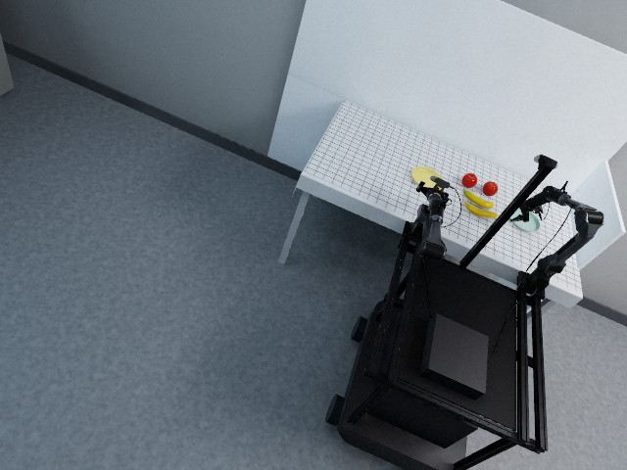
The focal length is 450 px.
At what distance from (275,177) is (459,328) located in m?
1.859

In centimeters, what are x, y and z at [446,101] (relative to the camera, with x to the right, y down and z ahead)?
(75.5, -76.1, 256.1)

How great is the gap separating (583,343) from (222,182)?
2661 mm

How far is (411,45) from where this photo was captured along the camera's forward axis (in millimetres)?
2416

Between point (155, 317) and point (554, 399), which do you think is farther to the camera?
point (554, 399)

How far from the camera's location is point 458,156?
8.804ft

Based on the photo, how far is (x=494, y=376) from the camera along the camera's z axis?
1.784m

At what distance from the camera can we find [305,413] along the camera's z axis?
7.265 ft

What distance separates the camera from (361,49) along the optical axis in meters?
2.515

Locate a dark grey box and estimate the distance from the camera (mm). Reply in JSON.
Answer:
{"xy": [460, 355], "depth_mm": 1718}

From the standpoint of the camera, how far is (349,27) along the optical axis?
245.6 cm

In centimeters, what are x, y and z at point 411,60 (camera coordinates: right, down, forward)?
(54.0, -95.8, 246.7)

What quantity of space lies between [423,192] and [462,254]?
378mm

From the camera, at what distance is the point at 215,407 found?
83.40 inches

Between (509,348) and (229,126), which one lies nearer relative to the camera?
(509,348)

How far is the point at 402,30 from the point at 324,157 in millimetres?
793

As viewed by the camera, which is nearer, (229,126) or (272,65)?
(272,65)

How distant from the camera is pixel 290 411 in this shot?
2.201 meters
